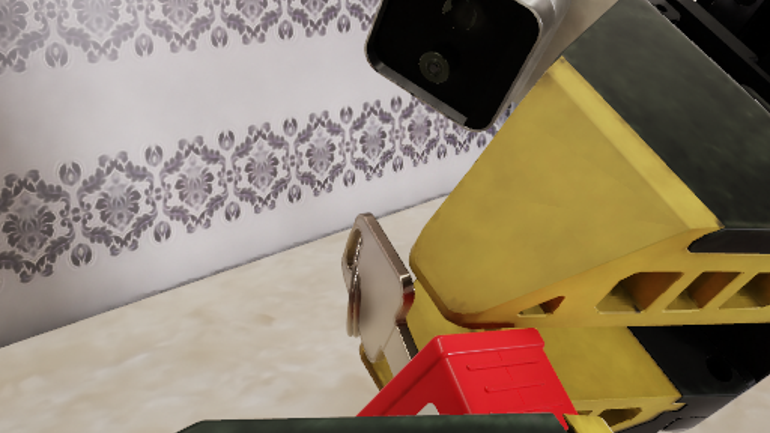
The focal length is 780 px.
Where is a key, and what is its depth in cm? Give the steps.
Location: (381, 271)
Endpoints: (373, 215), (384, 359)
Apparent size = √((384 - 373)² + (359 - 215)²) = 144 px
True size ≈ 2.4 cm
Distance = focal length · true size / apparent size = 780 · 2.4 / 144 = 13.0 cm
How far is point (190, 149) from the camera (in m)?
0.565
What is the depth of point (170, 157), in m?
0.555
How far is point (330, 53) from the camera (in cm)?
64.1
